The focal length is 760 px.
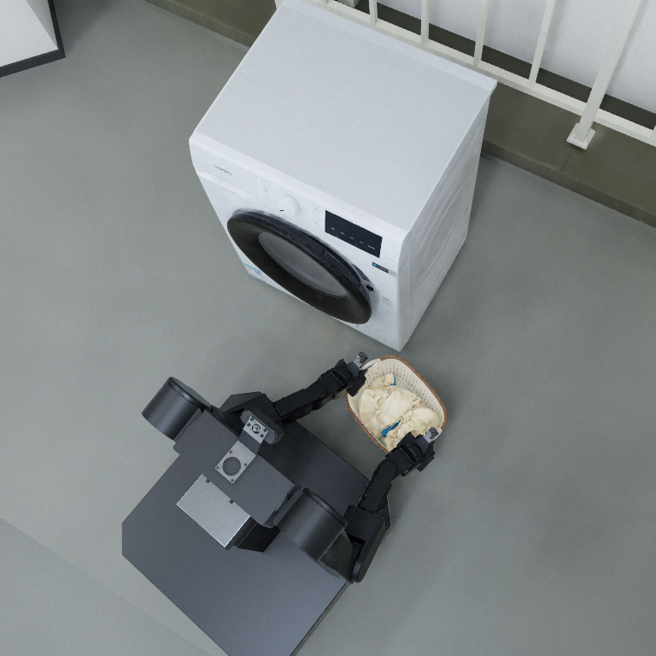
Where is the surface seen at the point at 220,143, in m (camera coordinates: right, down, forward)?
(-0.261, -0.451, 1.849)

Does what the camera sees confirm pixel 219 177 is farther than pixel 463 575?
No

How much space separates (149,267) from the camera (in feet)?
8.907

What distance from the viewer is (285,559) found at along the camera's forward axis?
2.112 m

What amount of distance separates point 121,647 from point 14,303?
4.067 feet

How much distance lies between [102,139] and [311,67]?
4.299 feet

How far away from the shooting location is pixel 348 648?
7.408 ft

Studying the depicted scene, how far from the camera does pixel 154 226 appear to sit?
108.84 inches

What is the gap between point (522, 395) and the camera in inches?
96.13

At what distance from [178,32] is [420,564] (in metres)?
2.214

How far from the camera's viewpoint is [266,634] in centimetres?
205.7

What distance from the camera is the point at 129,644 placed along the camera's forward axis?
7.620ft

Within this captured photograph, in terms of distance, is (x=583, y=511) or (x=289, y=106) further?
(x=583, y=511)

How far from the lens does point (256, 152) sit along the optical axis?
1830 mm

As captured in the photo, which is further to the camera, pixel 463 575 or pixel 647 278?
pixel 647 278

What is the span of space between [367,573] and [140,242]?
4.591 ft

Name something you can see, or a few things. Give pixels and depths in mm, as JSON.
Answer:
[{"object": "white washing machine", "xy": [313, 160], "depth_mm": 1808}]

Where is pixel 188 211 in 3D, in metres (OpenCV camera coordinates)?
(-0.510, -0.426, 2.770)
